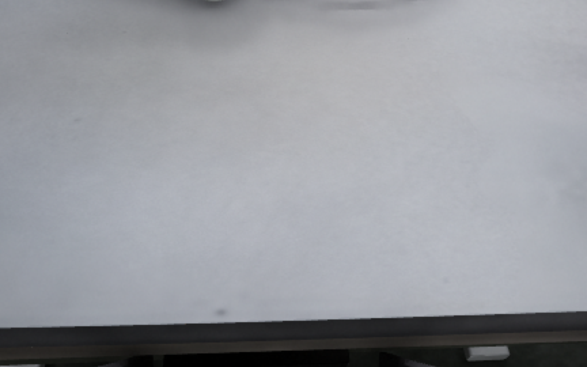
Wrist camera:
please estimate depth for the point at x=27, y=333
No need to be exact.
I'd say 16 centimetres.

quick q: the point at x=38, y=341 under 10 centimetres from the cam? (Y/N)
N

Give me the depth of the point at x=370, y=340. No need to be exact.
Approximately 19 centimetres.

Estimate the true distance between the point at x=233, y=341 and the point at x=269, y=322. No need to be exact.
Best guess: 2 centimetres.

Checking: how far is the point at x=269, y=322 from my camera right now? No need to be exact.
17 centimetres or so.

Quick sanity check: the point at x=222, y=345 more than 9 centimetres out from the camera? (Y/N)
Y

